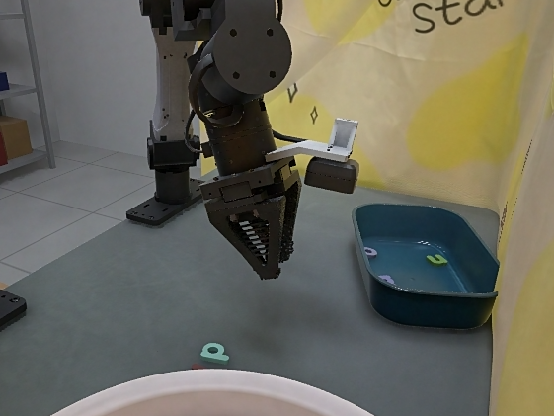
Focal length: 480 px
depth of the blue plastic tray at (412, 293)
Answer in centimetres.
approx. 56.0 cm
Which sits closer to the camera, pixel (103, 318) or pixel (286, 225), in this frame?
pixel (286, 225)
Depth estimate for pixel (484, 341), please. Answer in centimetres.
approx. 58.2 cm
